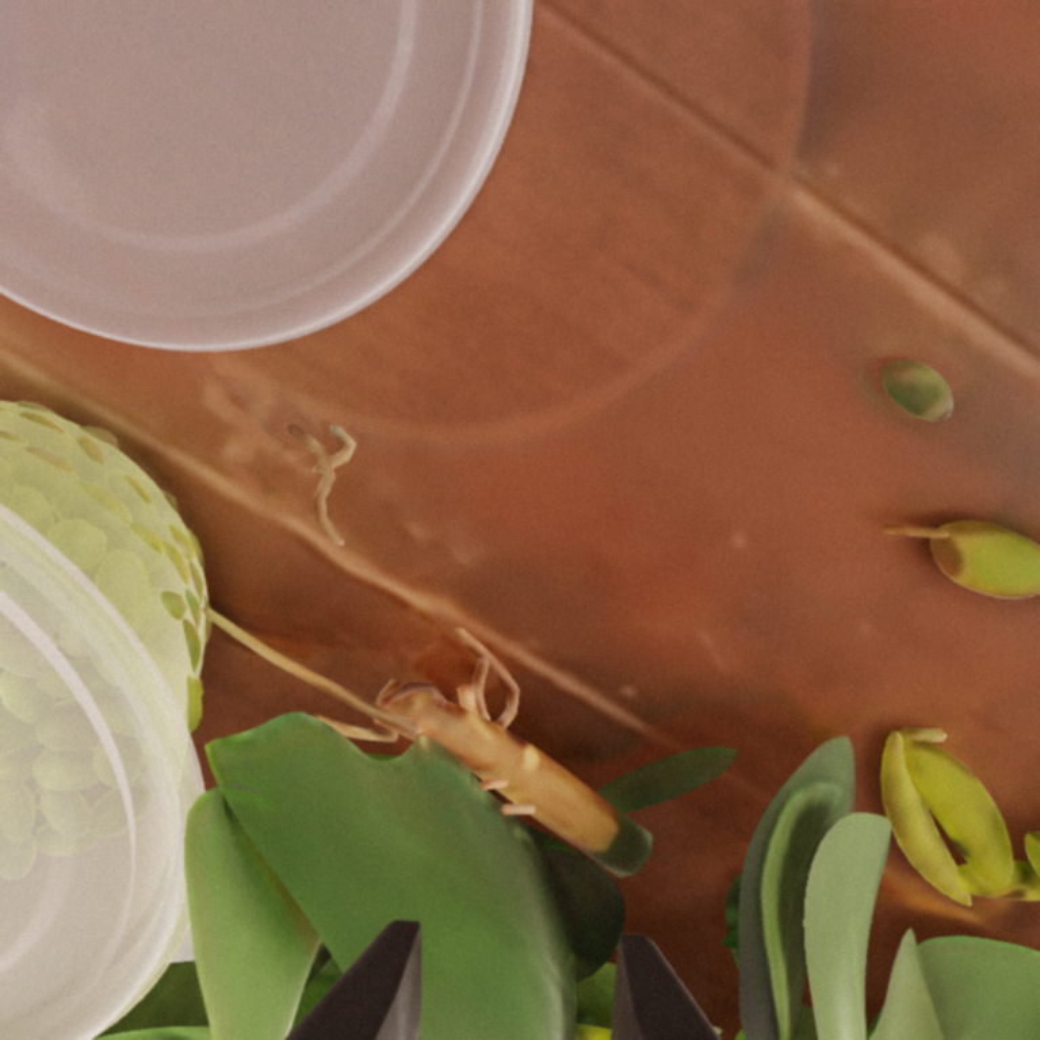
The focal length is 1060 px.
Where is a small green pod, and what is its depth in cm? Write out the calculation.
Position in the image: (998, 569)
Opposite edges: (953, 579), (974, 521)
Span in the image = √((974 - 953)² + (579 - 521)²) = 62 px
Actual span ≈ 1.2 cm
Depth = focal length · actual span / span in the image = 1060 · 1.2 / 62 = 20.5 cm
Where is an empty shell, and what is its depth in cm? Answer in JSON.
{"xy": [903, 821], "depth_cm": 22.9}
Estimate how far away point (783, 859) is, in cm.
20.8
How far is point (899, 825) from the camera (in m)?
0.23
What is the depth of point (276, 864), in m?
0.13
